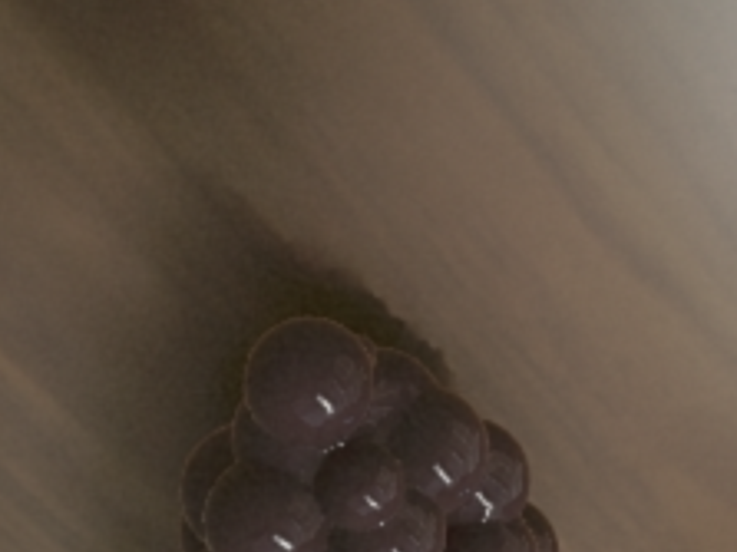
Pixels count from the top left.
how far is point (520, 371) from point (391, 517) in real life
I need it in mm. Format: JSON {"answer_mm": 56}
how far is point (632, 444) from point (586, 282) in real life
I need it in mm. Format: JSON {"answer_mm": 41}
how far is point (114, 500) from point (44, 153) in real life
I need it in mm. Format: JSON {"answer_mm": 77}
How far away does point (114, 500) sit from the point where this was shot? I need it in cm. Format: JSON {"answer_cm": 24.7}
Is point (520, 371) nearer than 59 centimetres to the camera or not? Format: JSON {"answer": true}
